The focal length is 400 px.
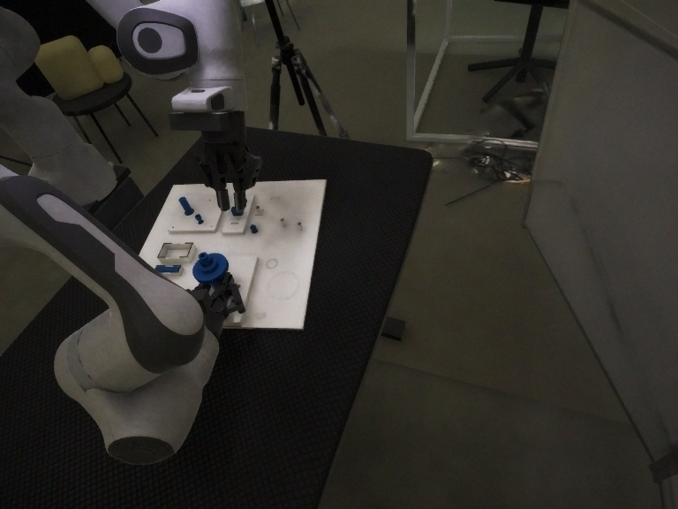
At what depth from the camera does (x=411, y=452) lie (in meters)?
1.24

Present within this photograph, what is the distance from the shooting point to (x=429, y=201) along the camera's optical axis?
6.194ft

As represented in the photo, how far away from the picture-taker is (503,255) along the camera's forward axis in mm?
1647

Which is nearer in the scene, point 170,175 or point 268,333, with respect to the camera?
point 268,333

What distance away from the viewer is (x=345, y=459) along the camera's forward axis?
125.6cm

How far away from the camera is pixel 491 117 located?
7.266 feet

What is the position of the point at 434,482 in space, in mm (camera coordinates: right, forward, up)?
(281, 1187, -671)

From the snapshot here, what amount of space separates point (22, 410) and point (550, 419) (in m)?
1.34

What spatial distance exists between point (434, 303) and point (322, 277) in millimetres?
885

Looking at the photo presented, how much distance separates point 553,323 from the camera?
4.727 feet

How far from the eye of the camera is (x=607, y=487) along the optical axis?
112.8 centimetres

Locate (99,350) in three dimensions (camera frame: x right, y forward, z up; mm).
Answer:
(-252, 424, -101)

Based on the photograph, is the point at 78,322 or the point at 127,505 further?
the point at 78,322

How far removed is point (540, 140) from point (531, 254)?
0.47 m

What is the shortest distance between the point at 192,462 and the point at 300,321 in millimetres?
267

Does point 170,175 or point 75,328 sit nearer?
point 75,328

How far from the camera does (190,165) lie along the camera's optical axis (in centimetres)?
104.8

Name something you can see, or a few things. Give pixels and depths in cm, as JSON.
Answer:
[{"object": "seat", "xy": [95, 101], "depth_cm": 214.9}, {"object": "office chair", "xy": [486, 98], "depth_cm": 226.9}, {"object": "light stand", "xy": [290, 59], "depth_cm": 109.2}, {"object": "large blue gear", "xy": [200, 274], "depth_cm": 70.2}]
